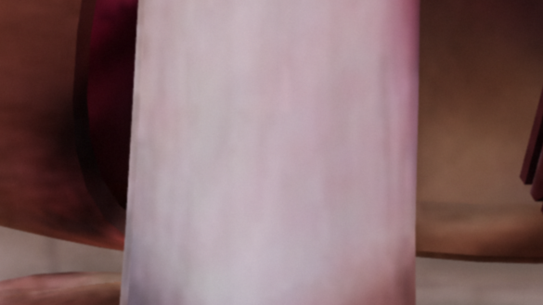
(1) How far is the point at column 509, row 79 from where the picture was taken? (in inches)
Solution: approximately 5.6 inches
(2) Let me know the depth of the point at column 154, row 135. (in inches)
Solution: approximately 3.0 inches
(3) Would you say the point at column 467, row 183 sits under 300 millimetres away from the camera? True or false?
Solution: true
